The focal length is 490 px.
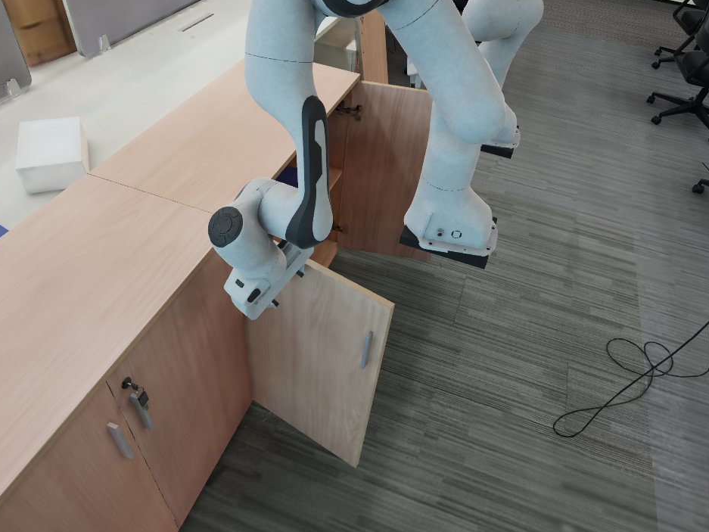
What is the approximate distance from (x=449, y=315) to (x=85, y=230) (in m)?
1.52

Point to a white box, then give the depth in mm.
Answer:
(57, 150), 1385 mm

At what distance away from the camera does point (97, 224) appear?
1100 millimetres

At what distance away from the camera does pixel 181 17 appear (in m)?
2.35

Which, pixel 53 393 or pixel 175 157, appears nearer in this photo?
pixel 53 393

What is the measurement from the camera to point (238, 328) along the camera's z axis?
4.593ft

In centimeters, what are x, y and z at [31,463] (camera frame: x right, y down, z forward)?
(-48.4, 29.6, 74.0)

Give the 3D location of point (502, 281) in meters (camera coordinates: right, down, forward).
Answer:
(0.708, 0.076, 2.355)

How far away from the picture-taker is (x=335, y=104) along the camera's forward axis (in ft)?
5.24

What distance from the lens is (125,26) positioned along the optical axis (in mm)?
2100

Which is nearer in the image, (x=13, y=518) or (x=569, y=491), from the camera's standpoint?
(x=13, y=518)

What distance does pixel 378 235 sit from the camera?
7.406 ft

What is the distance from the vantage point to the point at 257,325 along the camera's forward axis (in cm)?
140.3

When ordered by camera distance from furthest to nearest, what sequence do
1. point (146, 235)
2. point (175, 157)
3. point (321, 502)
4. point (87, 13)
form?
point (87, 13)
point (321, 502)
point (175, 157)
point (146, 235)

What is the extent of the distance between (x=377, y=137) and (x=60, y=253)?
4.000ft

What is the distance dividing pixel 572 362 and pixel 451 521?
87.6 centimetres

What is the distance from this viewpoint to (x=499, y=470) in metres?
1.71

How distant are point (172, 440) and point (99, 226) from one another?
21.18 inches
